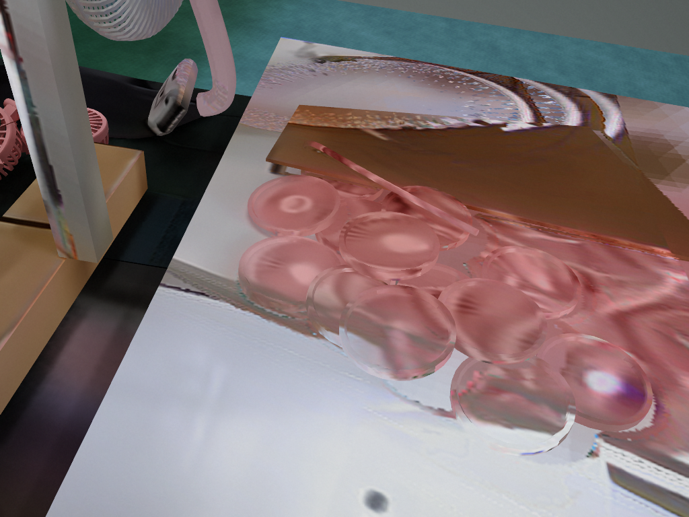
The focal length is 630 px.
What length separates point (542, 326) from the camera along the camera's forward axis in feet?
1.703

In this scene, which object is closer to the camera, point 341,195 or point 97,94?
point 341,195

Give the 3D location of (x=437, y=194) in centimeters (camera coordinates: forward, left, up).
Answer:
(66.1, -9.7, 6.6)

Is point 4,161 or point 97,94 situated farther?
point 97,94

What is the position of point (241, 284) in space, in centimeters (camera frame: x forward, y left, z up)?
(54.6, 8.8, -2.2)

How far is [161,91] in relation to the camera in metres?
0.804

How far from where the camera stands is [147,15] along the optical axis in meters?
0.696

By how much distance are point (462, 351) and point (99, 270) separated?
0.355 m

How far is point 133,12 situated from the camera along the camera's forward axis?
0.673 metres

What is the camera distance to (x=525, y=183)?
2.340 feet

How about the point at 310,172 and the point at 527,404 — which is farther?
the point at 310,172

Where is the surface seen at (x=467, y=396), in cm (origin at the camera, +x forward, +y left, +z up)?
(47.8, -9.3, -10.4)

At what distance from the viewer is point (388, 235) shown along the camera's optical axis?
58.7 cm

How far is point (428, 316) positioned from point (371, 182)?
211mm

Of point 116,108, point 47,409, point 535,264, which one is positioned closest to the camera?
point 47,409

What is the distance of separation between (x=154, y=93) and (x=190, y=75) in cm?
9.5

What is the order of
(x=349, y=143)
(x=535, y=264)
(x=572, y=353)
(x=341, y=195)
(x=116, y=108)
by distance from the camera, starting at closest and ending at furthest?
(x=572, y=353), (x=535, y=264), (x=341, y=195), (x=349, y=143), (x=116, y=108)

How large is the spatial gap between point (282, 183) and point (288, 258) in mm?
114

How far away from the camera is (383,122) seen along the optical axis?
0.776 meters

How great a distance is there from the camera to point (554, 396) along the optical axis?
0.479m

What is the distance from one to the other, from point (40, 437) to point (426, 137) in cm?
51.6

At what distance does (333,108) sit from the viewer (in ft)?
2.577

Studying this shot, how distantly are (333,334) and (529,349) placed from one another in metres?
0.155
